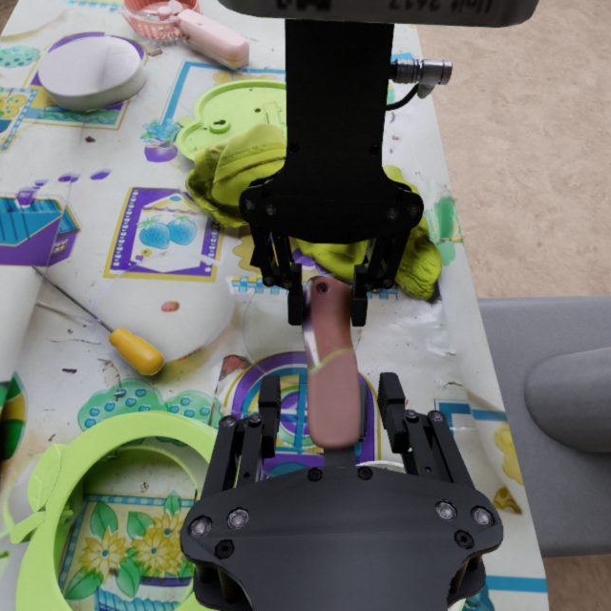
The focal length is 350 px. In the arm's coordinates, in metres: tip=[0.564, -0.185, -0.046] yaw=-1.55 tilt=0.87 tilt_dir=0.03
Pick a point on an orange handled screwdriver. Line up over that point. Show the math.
Orange handled screwdriver: pixel (119, 338)
Spot straight below the gripper: (327, 402)
Gap right in the picture: about -0.187 m
Gap up in the picture: about 0.079 m
Picture right, in the arm's axes = (cos(yaw), sin(yaw)) = (cos(-1.55), sin(-1.55)) = (0.021, -1.000)
Picture up, in the arm's axes = (-sin(yaw), cos(yaw)) = (1.000, 0.021)
Move = gap right * picture right + gap up * picture up = -0.187 * (0.021, -1.000) + 0.079 * (1.000, 0.021) = (0.075, 0.189) m
Goal = tip + move = (0.564, -0.185) + (0.075, 0.189) = (0.639, 0.004) m
Distance to move = sqrt(0.075^2 + 0.189^2) = 0.203 m
Already lined up (within 0.02 m)? 0.203 >= 0.02, so no
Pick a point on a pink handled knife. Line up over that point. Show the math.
Pink handled knife: pixel (332, 349)
Spot straight below the gripper: (327, 402)
Gap right in the picture: about 0.004 m
Gap up in the picture: about 0.030 m
Picture right, in the arm's axes = (cos(yaw), sin(yaw)) = (cos(-1.55), sin(-1.55)) = (0.021, -1.000)
Picture up, in the arm's axes = (-sin(yaw), cos(yaw)) = (1.000, 0.021)
Move = gap right * picture right + gap up * picture up = 0.004 * (0.021, -1.000) + 0.030 * (1.000, 0.021) = (0.030, -0.003) m
Goal = tip + move = (0.564, -0.185) + (0.030, -0.003) = (0.594, -0.188) m
Distance to move = sqrt(0.030^2 + (-0.003)^2) = 0.030 m
Already lined up (within 0.02 m)? 0.030 >= 0.02, so no
